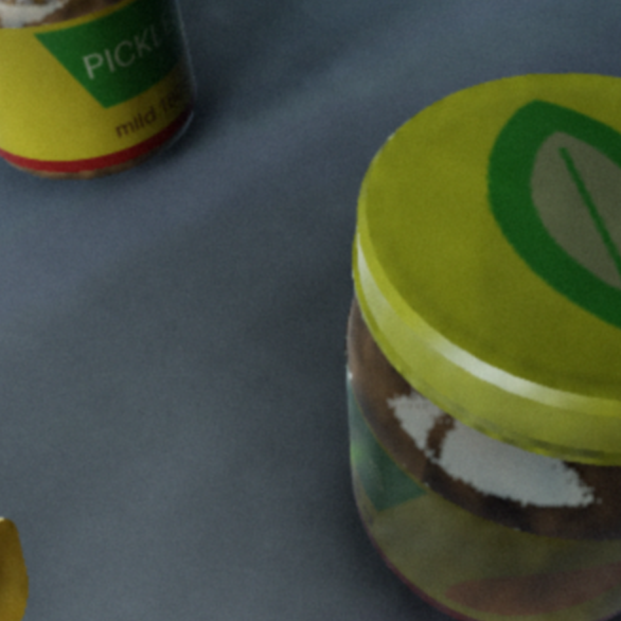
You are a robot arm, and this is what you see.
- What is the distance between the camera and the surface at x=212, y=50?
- 27.3cm.
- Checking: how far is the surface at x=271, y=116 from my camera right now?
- 24.7cm.
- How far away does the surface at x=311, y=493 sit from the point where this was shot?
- 16.2cm.
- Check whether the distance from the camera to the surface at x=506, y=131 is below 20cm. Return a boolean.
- True
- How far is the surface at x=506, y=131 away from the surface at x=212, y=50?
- 18.9cm.
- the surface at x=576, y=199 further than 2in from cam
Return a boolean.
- True
